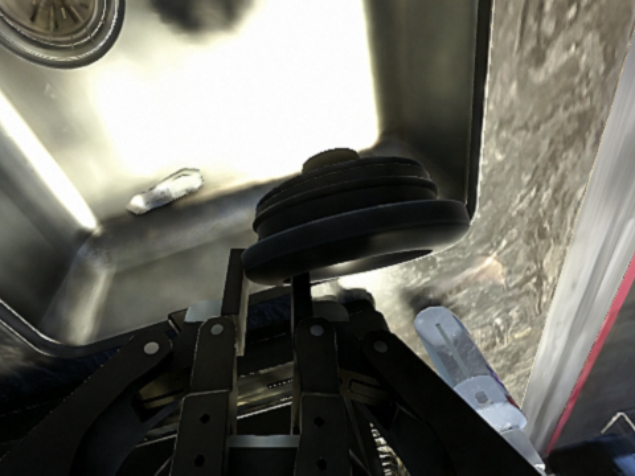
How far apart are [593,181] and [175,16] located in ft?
5.622

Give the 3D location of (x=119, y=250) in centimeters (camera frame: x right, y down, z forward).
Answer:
(-23.1, 1.5, 39.5)

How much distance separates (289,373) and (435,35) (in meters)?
0.313

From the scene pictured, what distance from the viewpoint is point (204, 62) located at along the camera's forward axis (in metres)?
0.315

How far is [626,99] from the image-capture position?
133.4 centimetres

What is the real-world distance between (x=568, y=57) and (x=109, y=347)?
0.403 metres

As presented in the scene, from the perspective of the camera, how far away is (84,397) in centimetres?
8.8

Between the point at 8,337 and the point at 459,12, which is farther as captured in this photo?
the point at 8,337

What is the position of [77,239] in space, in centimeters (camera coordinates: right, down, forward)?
(-26.6, 0.2, 37.0)

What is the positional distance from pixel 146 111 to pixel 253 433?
0.972 ft

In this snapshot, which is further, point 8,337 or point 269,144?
point 269,144

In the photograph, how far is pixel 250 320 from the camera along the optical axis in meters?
0.321

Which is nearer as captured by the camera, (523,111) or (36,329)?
(523,111)

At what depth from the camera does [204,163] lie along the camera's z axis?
1.215 feet

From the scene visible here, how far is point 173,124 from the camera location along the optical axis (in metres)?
0.340

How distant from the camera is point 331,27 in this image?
323 millimetres

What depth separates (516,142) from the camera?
268mm
